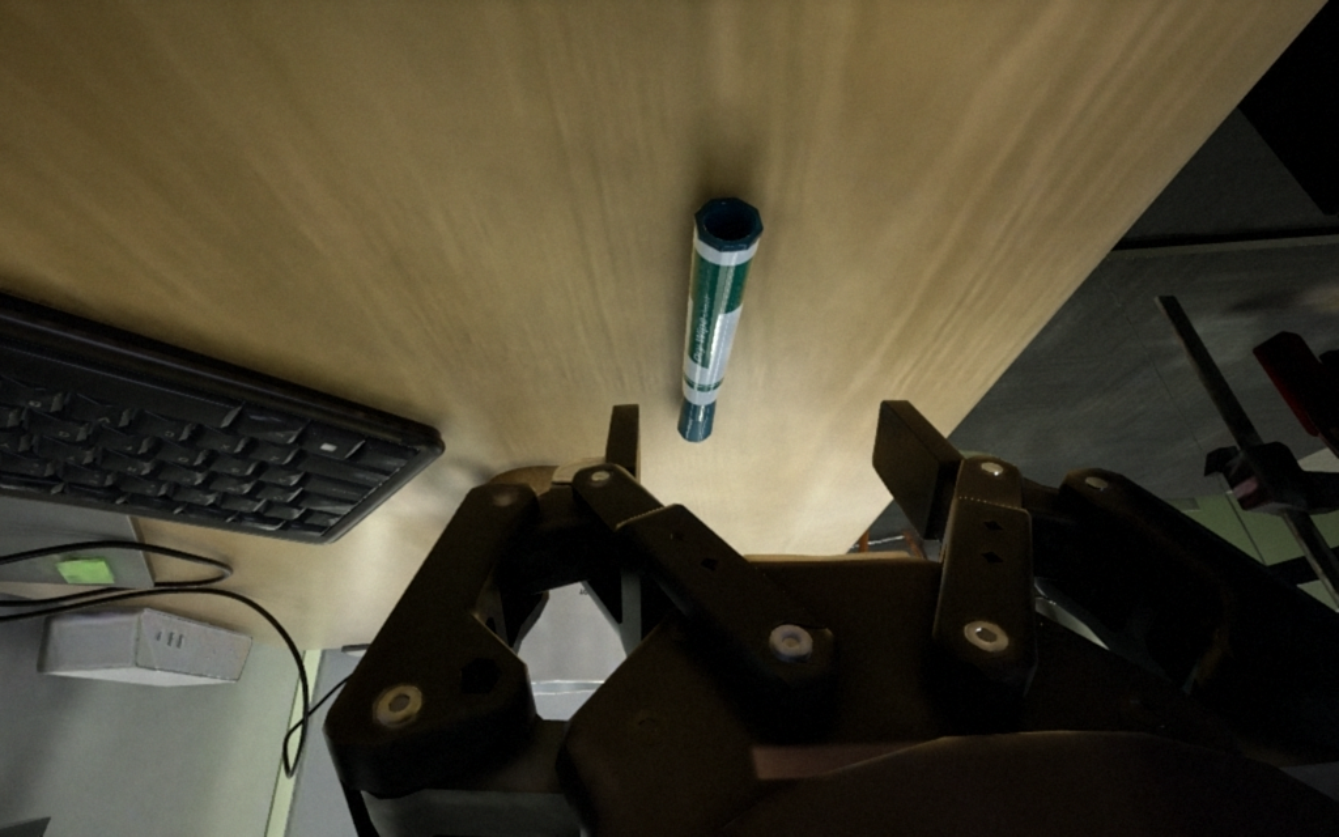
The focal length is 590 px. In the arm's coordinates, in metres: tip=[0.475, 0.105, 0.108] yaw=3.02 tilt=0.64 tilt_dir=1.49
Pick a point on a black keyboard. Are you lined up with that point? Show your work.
Black keyboard: pixel (97, 413)
Spot straight below the gripper: (737, 310)
Offset right in the picture ~ -0.235 m
Offset up in the picture ~ -0.042 m
Picture right, in the arm's axes = (cos(yaw), sin(yaw)) = (cos(3.02), sin(3.02)) = (-0.993, 0.121)
Picture up, in the arm's axes = (-sin(yaw), cos(yaw)) = (-0.121, -0.993)
Move = offset right * picture right + offset up * picture up = -0.235 * (-0.993, 0.121) + (-0.042) * (-0.121, -0.993) = (0.238, 0.013) m
New position = tip + move = (0.475, 0.105) + (0.238, 0.013) = (0.713, 0.118) m
Length of the move = sqrt(0.238**2 + 0.013**2) = 0.238 m
Lined up (within 0.02 m)? 0.238 >= 0.02, so no
